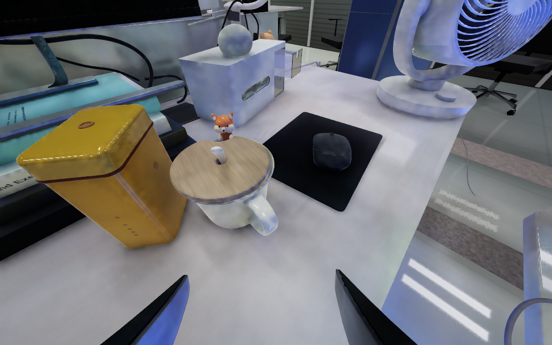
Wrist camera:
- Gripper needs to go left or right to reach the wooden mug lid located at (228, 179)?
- Hmm, left.
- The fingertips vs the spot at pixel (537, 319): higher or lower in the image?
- In the image, the fingertips appear higher than the spot at pixel (537, 319).
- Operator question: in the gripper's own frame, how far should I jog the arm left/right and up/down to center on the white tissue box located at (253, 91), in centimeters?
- Go 4.0 centimeters left and 12.9 centimeters up.
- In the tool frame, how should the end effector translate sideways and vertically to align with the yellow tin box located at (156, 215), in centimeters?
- Go 11.1 centimeters left and 1.4 centimeters down.
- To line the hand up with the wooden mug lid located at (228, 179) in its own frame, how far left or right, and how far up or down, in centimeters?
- It's 3.8 centimeters left and 2.4 centimeters up.
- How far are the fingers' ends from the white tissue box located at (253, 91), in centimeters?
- roughly 38.9 centimeters
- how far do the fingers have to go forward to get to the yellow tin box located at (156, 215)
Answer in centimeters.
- About 8.9 centimeters along the axis.
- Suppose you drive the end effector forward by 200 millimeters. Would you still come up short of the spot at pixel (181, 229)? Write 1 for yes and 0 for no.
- 0
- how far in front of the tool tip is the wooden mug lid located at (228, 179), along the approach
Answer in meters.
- 0.092 meters from the fingertips.
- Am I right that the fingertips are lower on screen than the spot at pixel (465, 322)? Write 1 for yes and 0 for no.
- 0.
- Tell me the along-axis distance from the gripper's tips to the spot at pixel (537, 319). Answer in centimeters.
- 4.4 centimeters.
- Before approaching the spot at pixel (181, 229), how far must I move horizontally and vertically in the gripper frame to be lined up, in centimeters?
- Move the gripper 10.8 centimeters left and 5.2 centimeters down.
